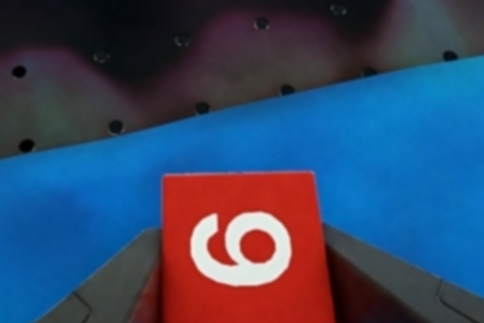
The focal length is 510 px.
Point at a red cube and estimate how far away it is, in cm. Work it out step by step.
Location: (254, 253)
Opposite edges: (162, 261), (326, 258)
Size in the image = sqrt((326 - 162)**2 + (261 - 258)**2) = 164 px
Actual size ~ 3.0 cm
Distance = focal length * actual size / size in the image = 510 * 3.0 / 164 = 9.3 cm
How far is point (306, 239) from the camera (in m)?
0.093
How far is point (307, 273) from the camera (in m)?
0.090
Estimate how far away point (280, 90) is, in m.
0.175
